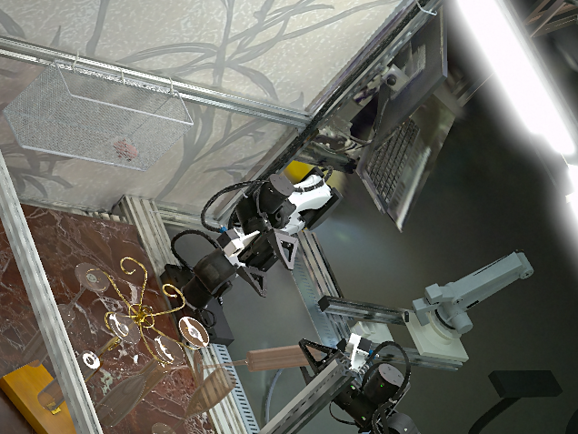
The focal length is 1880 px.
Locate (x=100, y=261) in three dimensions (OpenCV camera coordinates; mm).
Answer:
(-411, 97, 4086)

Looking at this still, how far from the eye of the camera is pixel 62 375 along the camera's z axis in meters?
3.17

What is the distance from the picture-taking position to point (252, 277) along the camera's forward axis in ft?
12.43

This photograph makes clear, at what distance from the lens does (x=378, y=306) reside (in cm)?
461.7

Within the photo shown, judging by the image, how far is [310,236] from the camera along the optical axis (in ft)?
15.41

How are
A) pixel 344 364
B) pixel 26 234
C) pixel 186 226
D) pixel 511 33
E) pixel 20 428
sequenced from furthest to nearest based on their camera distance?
pixel 186 226, pixel 511 33, pixel 20 428, pixel 26 234, pixel 344 364

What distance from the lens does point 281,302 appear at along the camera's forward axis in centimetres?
444.2

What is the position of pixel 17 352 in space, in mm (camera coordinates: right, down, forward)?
(-539, 269, 3720)

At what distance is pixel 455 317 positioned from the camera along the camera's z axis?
459.7 centimetres

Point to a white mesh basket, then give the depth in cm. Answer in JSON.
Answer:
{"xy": [101, 160], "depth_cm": 396.9}

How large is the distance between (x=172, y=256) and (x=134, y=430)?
59.6 centimetres

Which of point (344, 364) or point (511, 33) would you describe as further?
point (511, 33)

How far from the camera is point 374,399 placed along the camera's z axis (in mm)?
3607

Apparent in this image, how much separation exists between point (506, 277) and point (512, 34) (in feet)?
2.83

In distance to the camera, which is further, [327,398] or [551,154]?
[551,154]

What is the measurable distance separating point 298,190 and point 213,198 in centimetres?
20.7

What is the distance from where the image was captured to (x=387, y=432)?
11.772 ft

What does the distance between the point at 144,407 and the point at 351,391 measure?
47.5 centimetres
